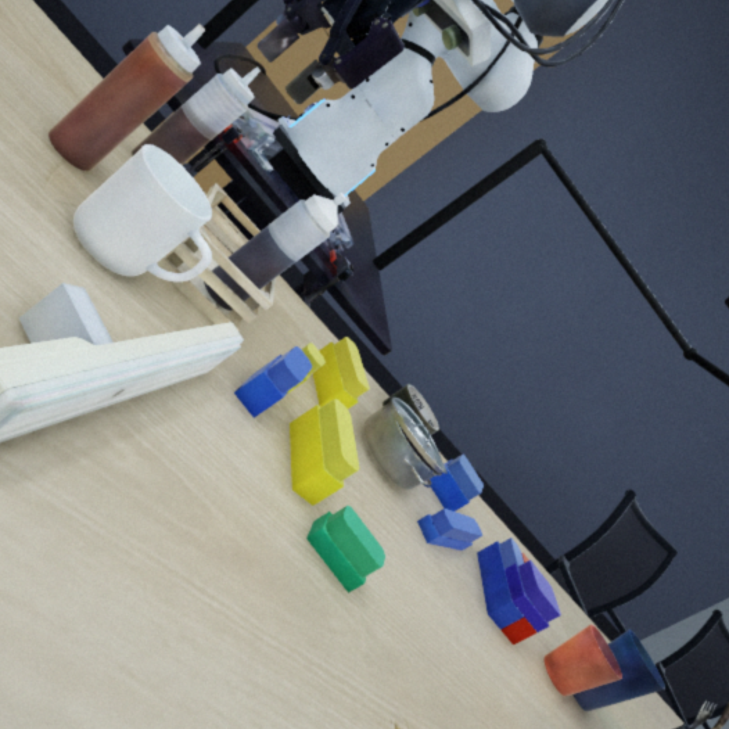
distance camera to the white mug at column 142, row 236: 48.1 centimetres.
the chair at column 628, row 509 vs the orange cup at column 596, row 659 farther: The chair.
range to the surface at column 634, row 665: 87.3 centimetres.
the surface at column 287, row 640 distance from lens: 42.7 centimetres.
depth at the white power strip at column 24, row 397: 28.4 centimetres.
